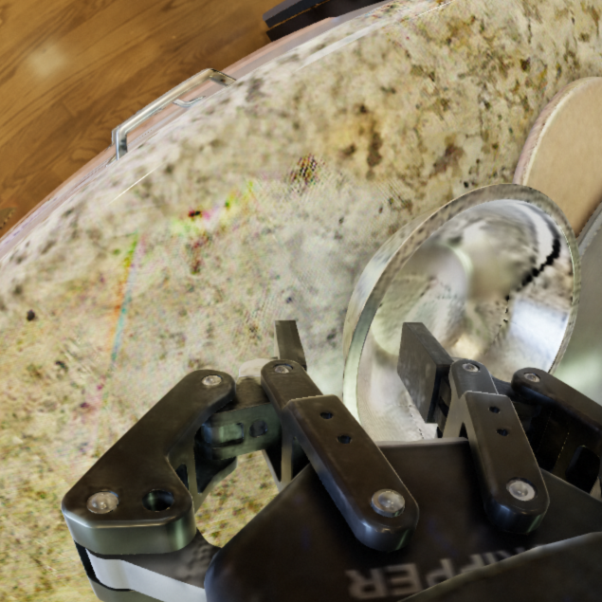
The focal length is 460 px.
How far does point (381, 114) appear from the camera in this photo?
0.590 ft

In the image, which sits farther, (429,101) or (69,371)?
(429,101)

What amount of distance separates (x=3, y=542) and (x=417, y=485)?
0.719 feet

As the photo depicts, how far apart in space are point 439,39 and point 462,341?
0.155 metres

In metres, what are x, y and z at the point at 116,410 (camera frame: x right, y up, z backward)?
(-0.079, -0.046, -0.180)

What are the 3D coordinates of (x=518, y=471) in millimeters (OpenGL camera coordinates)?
(41, -31, -74)

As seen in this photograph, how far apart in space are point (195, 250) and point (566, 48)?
0.231 m

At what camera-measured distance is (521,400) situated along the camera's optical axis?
0.389ft

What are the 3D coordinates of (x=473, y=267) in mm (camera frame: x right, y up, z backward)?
(89, 18, -227)

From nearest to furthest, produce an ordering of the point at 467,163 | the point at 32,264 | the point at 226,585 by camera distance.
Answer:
1. the point at 226,585
2. the point at 32,264
3. the point at 467,163

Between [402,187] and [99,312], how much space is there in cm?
13.7

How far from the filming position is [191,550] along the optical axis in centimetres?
7.0

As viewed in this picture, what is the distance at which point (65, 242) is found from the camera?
0.149 m

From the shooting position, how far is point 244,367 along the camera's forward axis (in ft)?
0.430

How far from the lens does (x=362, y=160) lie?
18.4 cm

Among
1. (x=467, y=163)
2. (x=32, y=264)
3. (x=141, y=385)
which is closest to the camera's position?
(x=32, y=264)

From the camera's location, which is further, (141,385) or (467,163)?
(467,163)

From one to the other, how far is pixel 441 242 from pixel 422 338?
3.17 inches

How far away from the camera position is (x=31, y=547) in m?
0.185

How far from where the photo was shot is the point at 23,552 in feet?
0.603

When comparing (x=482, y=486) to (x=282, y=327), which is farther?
(x=282, y=327)

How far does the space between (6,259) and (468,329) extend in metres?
0.225

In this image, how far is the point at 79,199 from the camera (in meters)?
0.152
